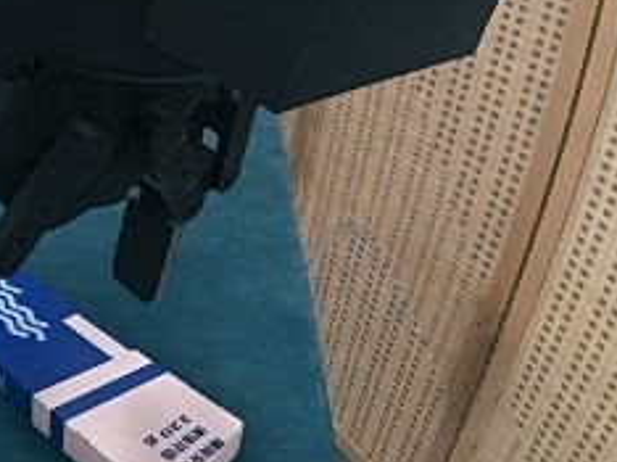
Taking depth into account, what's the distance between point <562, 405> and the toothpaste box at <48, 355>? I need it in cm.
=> 71.5 cm
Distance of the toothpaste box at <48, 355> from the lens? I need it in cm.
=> 27.2 cm
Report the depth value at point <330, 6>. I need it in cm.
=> 8.2 cm
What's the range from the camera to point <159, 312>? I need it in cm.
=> 34.8 cm
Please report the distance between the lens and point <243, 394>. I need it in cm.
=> 30.6 cm
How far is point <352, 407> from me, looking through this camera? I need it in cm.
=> 119.8 cm
